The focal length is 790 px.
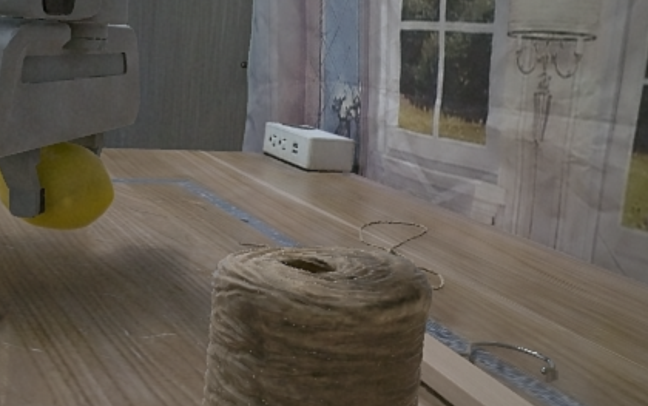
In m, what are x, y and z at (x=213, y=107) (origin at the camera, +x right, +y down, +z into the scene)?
(-0.334, -0.289, 2.383)

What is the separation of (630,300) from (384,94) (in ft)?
1.585

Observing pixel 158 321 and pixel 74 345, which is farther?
pixel 158 321

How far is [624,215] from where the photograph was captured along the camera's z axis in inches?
27.78

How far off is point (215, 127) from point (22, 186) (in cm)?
193.6

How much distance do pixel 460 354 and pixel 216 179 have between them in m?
0.535

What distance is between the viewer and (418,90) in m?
0.958

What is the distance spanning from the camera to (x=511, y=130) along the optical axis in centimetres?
82.6

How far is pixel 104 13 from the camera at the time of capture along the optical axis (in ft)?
1.567

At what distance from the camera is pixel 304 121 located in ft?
4.075

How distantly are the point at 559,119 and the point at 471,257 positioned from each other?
17.0 cm

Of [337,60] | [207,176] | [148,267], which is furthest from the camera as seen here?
[337,60]

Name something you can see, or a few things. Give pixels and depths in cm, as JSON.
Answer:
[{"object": "brown thread spool", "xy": [335, 377], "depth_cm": 21.8}]

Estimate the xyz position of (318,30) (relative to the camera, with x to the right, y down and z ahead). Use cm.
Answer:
(-0.8, -25.8, 117.8)

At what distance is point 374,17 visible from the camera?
3.396 feet

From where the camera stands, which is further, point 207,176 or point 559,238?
point 207,176

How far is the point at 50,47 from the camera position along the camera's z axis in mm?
456

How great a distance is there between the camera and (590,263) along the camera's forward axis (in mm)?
737
